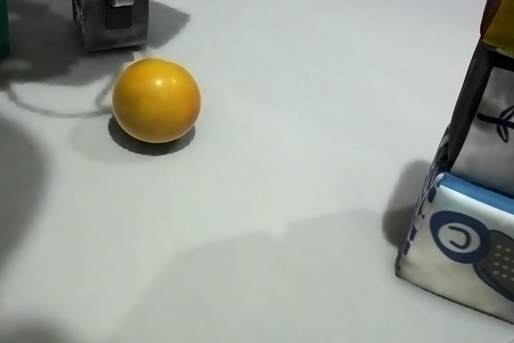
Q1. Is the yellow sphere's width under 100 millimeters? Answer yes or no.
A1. Yes.

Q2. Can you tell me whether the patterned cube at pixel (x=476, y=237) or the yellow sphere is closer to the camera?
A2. patterned cube

